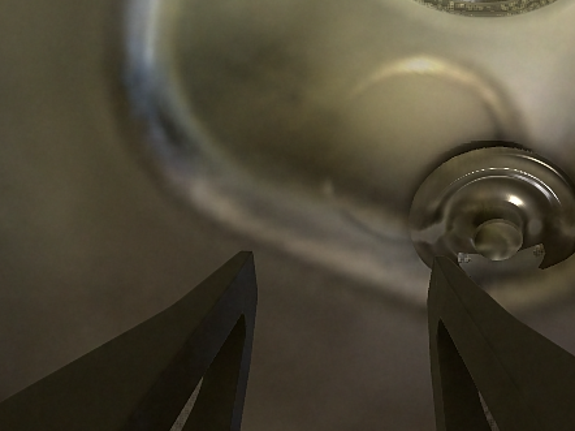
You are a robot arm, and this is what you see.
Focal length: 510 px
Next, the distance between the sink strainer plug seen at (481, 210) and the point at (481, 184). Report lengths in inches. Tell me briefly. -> 0.5 inches
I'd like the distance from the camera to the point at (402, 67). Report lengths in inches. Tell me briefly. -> About 8.2 inches from the camera.
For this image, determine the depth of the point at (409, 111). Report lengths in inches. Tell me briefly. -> 8.6 inches or so.
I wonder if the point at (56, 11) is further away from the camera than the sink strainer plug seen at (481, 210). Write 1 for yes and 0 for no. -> 0
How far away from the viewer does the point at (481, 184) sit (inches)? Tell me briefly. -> Close to 8.7 inches.
